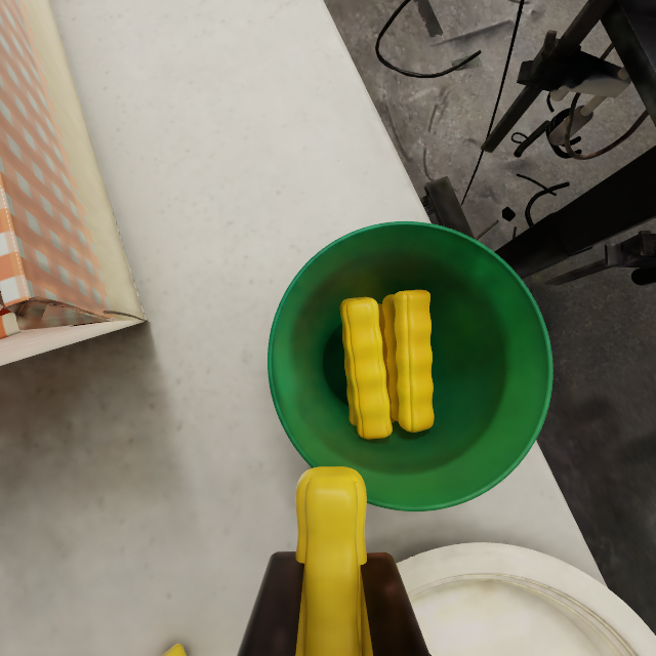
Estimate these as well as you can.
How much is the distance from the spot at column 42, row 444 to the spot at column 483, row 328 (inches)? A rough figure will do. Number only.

8

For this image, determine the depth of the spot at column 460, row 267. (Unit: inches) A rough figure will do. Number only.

4

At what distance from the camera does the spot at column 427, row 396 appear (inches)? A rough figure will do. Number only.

5

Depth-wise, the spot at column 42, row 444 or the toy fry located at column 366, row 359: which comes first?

toy fry located at column 366, row 359

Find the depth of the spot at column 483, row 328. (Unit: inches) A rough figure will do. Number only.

5

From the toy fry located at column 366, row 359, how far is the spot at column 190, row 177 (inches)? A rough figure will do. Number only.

6

